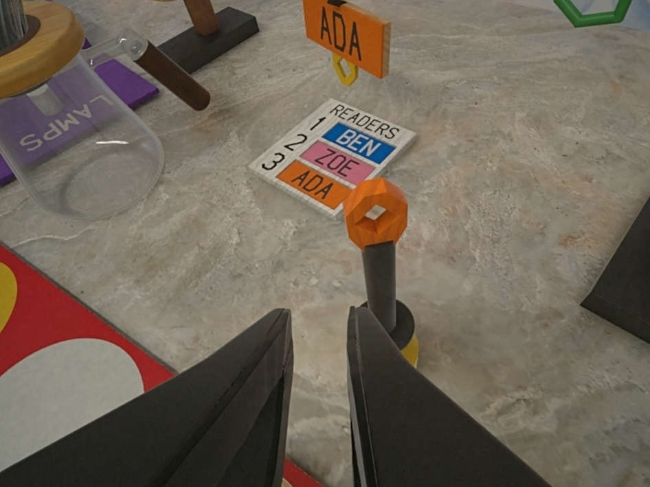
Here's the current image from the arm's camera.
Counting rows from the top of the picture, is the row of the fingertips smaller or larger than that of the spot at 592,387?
Smaller
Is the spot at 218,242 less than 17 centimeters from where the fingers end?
No
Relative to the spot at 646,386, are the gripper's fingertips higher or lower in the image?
Higher
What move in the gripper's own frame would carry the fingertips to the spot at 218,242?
Left 9.3 centimeters; down 6.7 centimeters; forward 19.2 centimeters
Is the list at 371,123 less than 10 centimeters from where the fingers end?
No
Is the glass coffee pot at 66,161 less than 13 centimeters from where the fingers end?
No
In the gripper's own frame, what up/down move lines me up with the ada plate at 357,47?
Up 6.1 centimeters
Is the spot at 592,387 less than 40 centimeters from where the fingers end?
Yes
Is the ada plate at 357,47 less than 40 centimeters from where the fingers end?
Yes
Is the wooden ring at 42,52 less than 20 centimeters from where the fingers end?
No
